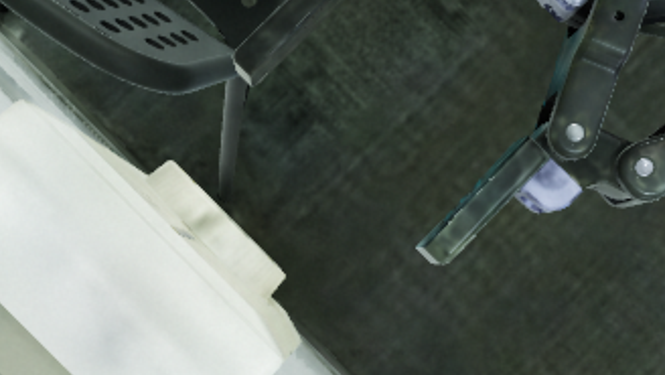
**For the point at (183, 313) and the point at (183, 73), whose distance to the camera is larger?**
point at (183, 73)

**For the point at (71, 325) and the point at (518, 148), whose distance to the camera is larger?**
point at (518, 148)

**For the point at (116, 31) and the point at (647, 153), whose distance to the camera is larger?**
point at (116, 31)

